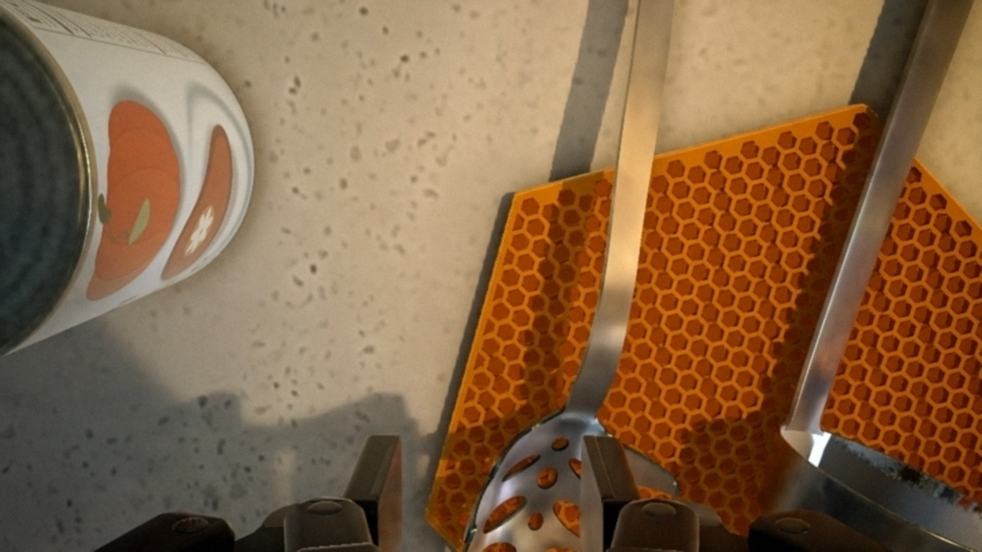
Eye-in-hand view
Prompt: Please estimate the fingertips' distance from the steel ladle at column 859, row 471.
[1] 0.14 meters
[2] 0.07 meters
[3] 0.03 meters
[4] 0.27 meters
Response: 1

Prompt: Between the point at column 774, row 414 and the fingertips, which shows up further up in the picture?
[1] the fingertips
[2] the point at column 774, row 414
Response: 2

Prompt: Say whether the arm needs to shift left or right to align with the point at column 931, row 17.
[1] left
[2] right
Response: 2

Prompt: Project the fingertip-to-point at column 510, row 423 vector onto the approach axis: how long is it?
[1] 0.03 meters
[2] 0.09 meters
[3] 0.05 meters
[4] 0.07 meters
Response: 2

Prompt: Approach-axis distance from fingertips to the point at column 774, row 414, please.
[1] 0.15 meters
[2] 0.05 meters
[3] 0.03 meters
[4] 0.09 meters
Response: 4

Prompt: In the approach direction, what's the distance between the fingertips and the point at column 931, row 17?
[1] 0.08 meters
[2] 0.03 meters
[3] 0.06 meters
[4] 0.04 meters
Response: 1

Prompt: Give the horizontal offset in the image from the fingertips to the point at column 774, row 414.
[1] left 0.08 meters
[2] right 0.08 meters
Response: 2

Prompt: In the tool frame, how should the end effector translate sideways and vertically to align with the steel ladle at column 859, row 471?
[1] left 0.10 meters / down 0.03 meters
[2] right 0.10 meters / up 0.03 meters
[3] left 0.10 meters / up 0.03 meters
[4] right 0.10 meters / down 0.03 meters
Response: 4

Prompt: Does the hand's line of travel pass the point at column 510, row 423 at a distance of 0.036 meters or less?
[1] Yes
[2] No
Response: 1

